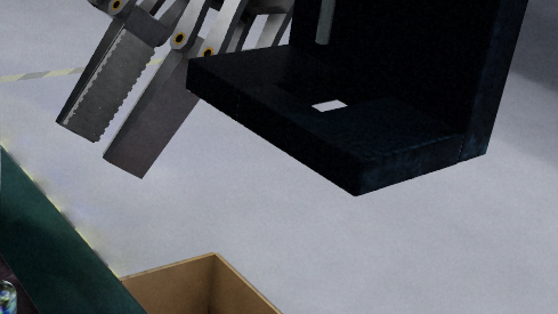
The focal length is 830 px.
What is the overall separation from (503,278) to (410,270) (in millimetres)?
216

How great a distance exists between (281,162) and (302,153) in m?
2.061

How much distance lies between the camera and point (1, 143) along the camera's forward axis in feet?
6.938

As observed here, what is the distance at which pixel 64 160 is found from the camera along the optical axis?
208.0cm

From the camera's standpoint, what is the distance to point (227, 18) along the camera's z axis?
351 mm

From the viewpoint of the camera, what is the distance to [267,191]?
2082 millimetres

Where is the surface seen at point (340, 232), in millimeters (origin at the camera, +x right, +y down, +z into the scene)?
(144, 176, 1952)

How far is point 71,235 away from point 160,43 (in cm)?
12.0

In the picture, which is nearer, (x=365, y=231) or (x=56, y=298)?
(x=56, y=298)

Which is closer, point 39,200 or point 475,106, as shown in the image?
point 475,106

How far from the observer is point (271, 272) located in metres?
1.765

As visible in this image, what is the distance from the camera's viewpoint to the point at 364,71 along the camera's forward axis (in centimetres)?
20.0

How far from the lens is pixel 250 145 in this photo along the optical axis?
2.303 metres

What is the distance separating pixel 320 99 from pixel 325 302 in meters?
1.526

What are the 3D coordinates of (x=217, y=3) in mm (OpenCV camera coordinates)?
(-28, -69, 377)

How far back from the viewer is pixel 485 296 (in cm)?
179.6

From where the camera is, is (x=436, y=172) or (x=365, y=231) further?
(x=436, y=172)
